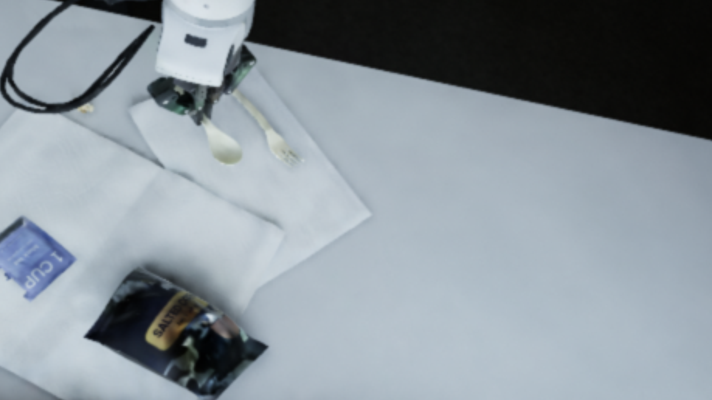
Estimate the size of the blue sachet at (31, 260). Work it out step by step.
Real span: about 8.1 cm
Opposite edges: (0, 232), (53, 280)
Span in pixels = sqrt((53 - 0)^2 + (280 - 232)^2) = 72 px
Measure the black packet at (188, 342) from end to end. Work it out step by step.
Real span: about 15.7 cm
Opposite edges: (110, 300), (241, 372)
Span in pixels = sqrt((241 - 110)^2 + (372 - 300)^2) = 149 px
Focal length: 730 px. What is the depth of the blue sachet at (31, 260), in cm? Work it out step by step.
Depth = focal length * real span / span in pixels = 730 * 8.1 / 72 = 82.1 cm
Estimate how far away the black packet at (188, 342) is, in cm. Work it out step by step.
Depth = focal length * real span / span in pixels = 730 * 15.7 / 149 = 76.9 cm
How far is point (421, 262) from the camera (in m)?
0.93
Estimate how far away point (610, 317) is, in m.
0.97
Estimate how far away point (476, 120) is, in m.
1.06
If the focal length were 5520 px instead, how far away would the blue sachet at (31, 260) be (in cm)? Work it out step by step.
Depth = focal length * real span / span in pixels = 5520 * 8.1 / 72 = 621.0 cm
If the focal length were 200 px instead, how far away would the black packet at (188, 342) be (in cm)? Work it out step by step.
Depth = focal length * real span / span in pixels = 200 * 15.7 / 149 = 21.1 cm
